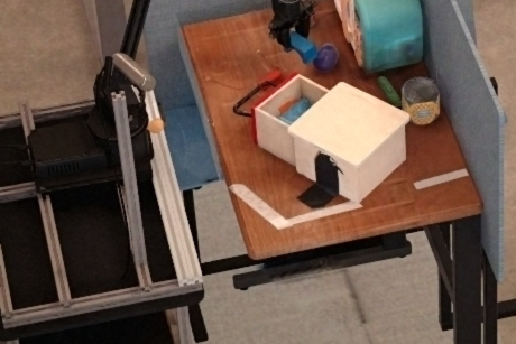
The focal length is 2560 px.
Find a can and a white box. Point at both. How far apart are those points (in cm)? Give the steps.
Can: pixel (422, 95), depth ≈ 440.4 cm
White box: pixel (326, 142), depth ≈ 425.1 cm
Gap in the image plane ≈ 18.1 cm
Depth gap = 440.4 − 425.1 = 15.3 cm
Total distance = √(gap in the image plane² + depth gap²) = √(18.1² + 15.3²) = 23.7 cm
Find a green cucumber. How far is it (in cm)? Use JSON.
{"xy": [383, 85], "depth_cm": 448.1}
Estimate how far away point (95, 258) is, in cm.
425.7
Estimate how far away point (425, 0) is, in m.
4.44
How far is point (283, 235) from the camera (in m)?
4.24
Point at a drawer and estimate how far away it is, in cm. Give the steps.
Position in the image: (264, 137)
Edge pixels: (259, 146), (298, 73)
Span in pixels = √((298 − 259)² + (146 − 73)²) = 83 px
True span ≈ 14.2 cm
Distance from the camera = focal length × true span / span in pixels = 2560 × 14.2 / 83 = 438.0 cm
